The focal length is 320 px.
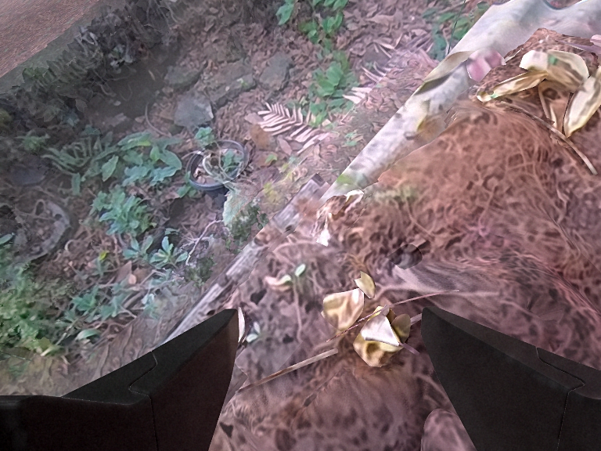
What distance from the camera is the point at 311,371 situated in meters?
0.226

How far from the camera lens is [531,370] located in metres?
0.061

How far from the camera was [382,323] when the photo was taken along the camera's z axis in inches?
7.22

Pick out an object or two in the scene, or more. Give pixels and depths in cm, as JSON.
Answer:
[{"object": "dried curled leaf", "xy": [573, 68], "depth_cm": 31.8}, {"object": "dried arched leaf", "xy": [329, 229], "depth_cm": 29.6}, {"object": "dried cream leaf", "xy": [338, 312], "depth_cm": 25.0}]

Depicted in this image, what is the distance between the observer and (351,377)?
207 mm

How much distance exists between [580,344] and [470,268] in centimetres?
6.9

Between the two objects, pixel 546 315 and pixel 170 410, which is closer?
pixel 170 410

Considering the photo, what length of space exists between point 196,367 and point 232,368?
0.086ft

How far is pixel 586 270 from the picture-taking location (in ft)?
0.714

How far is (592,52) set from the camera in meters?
0.315

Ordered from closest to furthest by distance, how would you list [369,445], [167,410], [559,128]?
[167,410]
[369,445]
[559,128]

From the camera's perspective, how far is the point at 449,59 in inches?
15.30

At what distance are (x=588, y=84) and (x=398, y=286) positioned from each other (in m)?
0.271

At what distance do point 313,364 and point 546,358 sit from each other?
0.613 feet

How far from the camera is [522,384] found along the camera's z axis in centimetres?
6.3

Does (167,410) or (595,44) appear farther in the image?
(595,44)

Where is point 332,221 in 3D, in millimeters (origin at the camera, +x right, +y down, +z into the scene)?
(30, -3, 296)

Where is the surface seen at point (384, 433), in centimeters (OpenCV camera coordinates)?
(4.4, 10.9, 16.7)
